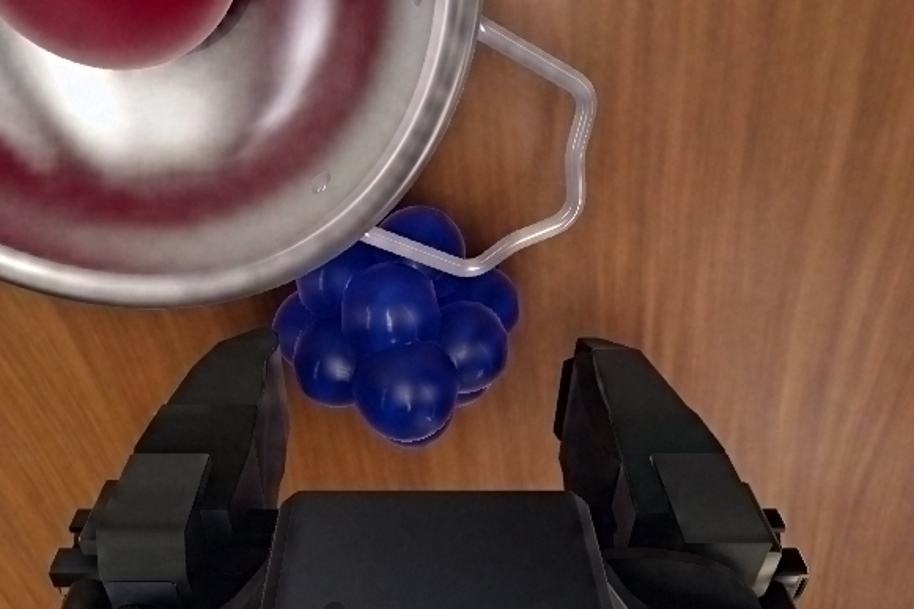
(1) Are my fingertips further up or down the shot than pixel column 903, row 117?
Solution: down
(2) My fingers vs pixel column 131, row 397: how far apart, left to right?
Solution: left by 66 millimetres
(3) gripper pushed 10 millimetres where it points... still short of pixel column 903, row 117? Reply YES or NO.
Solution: YES
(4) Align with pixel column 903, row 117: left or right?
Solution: right
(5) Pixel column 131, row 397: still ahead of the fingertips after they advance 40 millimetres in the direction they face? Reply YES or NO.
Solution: NO
